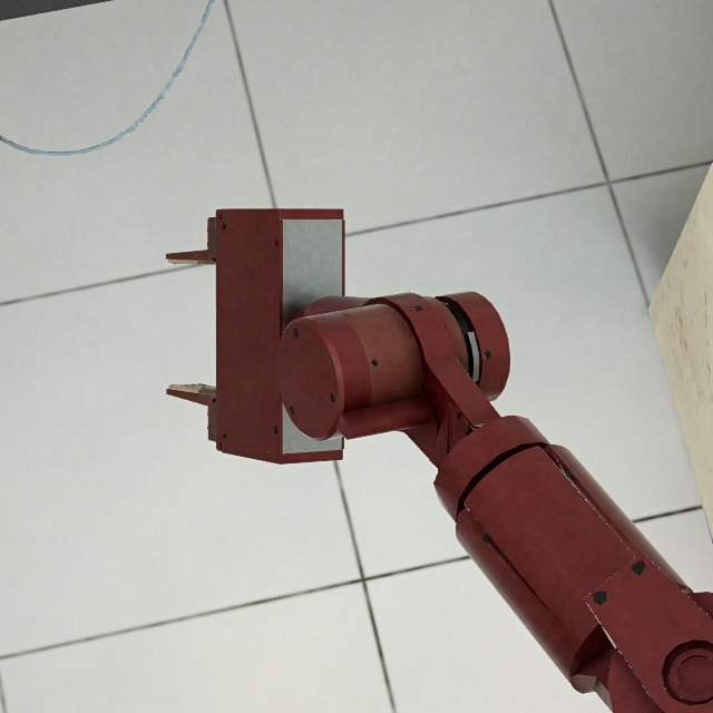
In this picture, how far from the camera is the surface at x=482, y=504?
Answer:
It's about 891 millimetres away.
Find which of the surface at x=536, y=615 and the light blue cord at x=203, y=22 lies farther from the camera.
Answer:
That would be the light blue cord at x=203, y=22.
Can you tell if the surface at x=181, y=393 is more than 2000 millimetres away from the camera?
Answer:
No.
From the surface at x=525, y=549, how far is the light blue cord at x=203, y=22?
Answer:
About 1014 millimetres, straight-line.
